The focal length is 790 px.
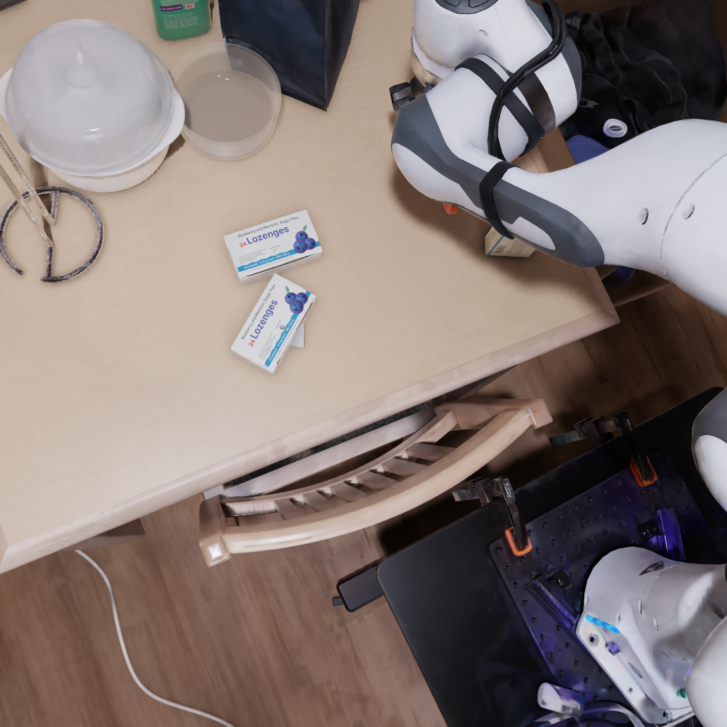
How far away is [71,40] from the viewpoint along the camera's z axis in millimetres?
966

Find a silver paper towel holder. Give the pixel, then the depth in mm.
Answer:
(21, 201), 909 mm

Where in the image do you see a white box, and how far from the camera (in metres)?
(276,233), 1.074 metres

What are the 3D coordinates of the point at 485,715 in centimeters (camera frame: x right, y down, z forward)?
(16.1, 46.7, 104.6)

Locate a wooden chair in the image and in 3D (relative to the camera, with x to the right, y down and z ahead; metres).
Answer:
[419, 441], at (0.091, 0.126, 1.288)

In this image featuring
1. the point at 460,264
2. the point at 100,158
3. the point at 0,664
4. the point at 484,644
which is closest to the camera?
the point at 100,158

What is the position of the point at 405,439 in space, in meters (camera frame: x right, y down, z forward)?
(0.091, 0.165, 1.724)

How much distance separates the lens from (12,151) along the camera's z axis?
108.0 cm

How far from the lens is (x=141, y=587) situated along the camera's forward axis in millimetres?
1719

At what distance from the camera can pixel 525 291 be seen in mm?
1139

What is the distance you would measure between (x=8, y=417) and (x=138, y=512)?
0.671 feet

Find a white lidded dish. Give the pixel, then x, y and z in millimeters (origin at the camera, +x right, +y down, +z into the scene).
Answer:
(74, 78), at (-349, -344, 955)

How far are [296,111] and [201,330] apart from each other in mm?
354

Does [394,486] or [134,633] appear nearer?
[394,486]

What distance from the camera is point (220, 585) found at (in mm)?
1742

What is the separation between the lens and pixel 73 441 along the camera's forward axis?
101.3 centimetres

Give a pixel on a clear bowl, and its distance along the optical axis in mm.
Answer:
(242,87), 1137 mm

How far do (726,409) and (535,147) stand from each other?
79.0 cm

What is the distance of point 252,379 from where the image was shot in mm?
1060

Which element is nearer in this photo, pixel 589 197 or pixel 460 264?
pixel 589 197

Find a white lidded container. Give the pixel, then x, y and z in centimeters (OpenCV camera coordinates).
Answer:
(117,179), at (-32.4, -24.2, 103.9)

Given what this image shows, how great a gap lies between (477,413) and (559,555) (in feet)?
0.770

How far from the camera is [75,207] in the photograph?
1076mm
